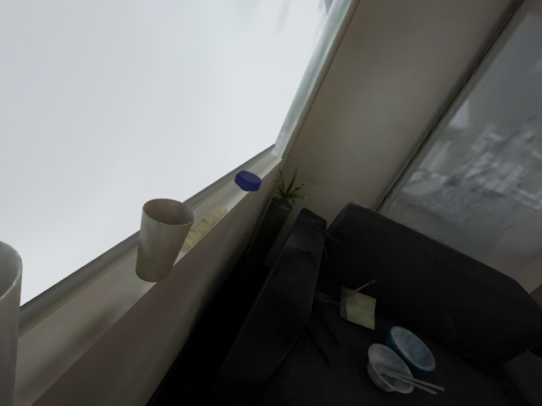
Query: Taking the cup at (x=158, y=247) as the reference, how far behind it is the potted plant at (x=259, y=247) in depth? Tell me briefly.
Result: Close to 45.0 inches.
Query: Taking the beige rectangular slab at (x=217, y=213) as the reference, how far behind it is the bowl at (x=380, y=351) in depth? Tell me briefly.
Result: Close to 14.8 inches.
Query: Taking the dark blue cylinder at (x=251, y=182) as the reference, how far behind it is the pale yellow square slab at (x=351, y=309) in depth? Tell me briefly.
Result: Close to 13.9 inches.
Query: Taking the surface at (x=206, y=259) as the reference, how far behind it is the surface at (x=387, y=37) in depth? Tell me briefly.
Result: Close to 24.2 inches.
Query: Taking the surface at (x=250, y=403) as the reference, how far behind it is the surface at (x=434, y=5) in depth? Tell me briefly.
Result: Close to 10.1 inches.
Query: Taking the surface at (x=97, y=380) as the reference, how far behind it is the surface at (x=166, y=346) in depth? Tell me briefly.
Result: Close to 13.7 inches.
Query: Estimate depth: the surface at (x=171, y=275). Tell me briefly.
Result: 16.7 inches.
